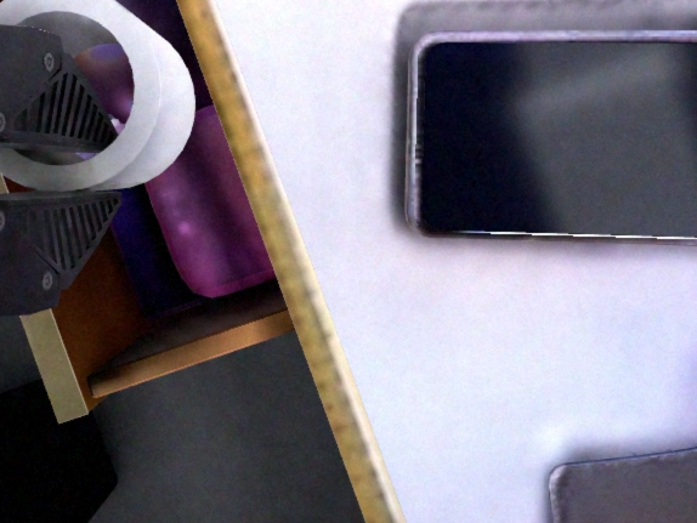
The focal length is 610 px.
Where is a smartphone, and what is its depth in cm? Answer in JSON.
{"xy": [492, 134], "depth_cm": 21.7}
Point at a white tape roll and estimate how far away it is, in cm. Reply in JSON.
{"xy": [141, 137], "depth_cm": 18.5}
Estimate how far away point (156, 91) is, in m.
0.184
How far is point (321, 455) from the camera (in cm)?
67.9
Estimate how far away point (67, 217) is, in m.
0.168
